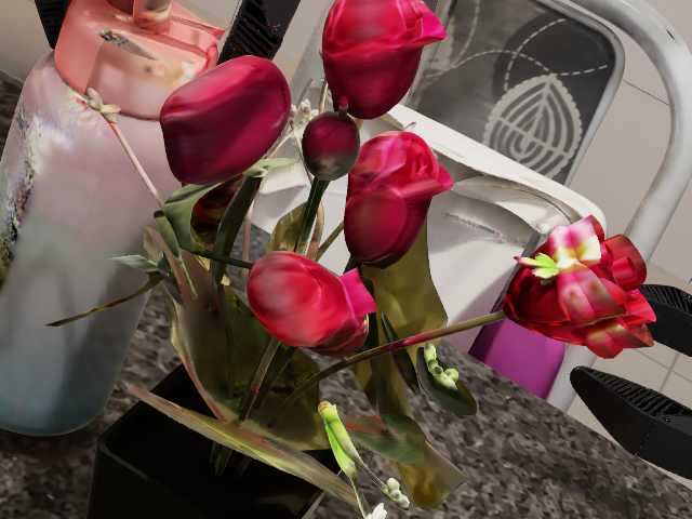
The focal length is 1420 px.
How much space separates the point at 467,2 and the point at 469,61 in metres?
0.047

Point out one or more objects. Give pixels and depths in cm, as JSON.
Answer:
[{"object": "red rose bouquet", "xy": [182, 461], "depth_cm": 74.3}]

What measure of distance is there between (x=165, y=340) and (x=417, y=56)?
43.7cm

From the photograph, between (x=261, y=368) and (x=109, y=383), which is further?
(x=109, y=383)

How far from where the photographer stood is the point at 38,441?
86.1cm

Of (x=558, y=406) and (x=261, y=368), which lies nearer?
(x=261, y=368)

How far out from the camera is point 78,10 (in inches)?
28.46

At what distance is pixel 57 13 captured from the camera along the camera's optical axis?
73.5 centimetres

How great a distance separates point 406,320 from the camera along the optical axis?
79.3 cm

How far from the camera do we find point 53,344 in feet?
2.600

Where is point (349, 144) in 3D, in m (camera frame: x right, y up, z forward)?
(0.002, 0.049, 0.605)

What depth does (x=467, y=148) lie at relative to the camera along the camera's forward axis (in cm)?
107.7

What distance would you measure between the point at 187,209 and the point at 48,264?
0.156 meters

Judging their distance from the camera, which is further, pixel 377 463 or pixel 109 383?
pixel 377 463

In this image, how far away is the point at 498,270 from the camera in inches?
43.68

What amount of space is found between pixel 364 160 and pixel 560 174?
1.718 feet

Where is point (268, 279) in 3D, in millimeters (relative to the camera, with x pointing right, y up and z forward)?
(-31, -8, 579)

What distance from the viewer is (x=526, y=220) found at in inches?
42.40
